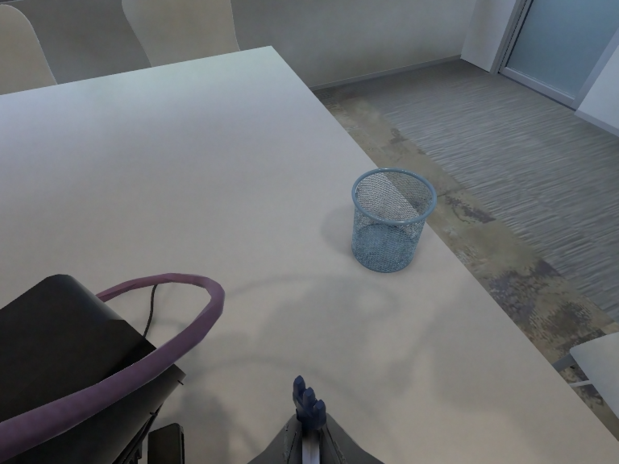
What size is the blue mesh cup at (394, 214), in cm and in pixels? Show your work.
Real span ~ 12.6 cm
Edges: (394, 167), (394, 272)
Span in the image = 272 - 167 = 105 px
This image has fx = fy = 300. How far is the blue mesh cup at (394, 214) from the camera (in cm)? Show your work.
Distance from the camera = focal length * real span / span in the image = 300 * 12.6 / 105 = 36.0 cm
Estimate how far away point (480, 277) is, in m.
1.55
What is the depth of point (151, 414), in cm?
12.1
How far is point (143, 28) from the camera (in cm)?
124.0
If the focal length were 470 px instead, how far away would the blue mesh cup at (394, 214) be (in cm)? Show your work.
Distance from the camera = focal length * real span / span in the image = 470 * 12.6 / 105 = 56.4 cm
